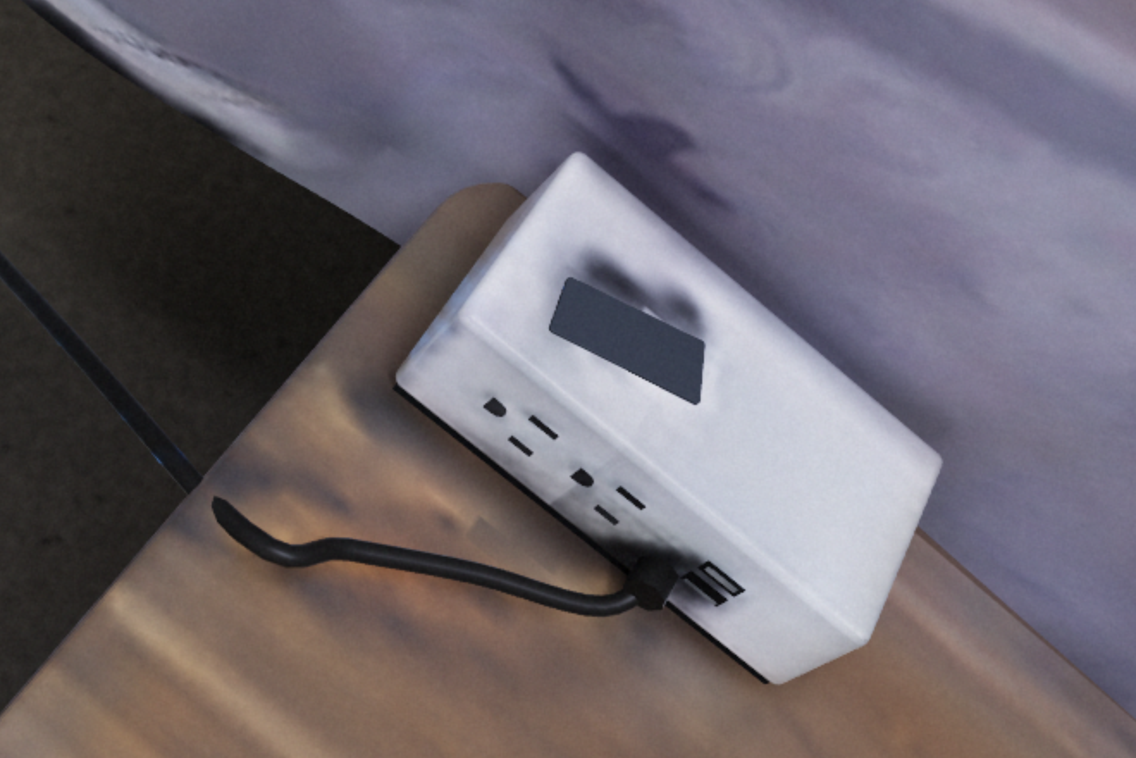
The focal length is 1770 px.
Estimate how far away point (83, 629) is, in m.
0.412
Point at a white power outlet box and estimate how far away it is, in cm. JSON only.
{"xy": [580, 391], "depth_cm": 45.1}
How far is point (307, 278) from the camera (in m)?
1.509
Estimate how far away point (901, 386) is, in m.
0.517
